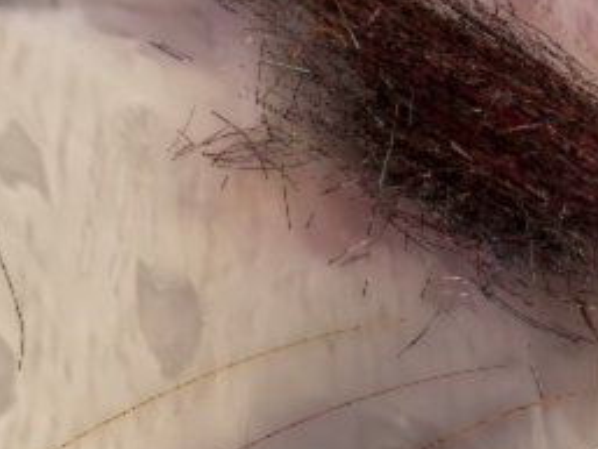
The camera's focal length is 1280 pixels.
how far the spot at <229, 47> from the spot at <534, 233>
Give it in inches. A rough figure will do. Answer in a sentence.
From the spot at <229, 47> to the spot at <534, 233> it is 7 in.

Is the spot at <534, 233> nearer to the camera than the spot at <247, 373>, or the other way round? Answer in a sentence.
Comparing the spot at <247, 373> with the spot at <534, 233>, the nearer to the camera is the spot at <247, 373>.

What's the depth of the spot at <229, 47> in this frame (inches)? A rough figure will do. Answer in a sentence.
The distance between the lens and the spot at <229, 47> is 23 in.

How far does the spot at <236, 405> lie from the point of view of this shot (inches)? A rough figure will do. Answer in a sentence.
From the viewpoint of this photo, the spot at <236, 405> is 20 in away.

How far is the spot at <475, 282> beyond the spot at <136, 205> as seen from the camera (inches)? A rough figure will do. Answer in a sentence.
The range offset of the spot at <475, 282> beyond the spot at <136, 205> is 3 in.

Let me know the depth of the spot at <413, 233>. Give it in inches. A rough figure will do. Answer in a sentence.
The z-distance from the camera to the spot at <413, 233> is 24 in.

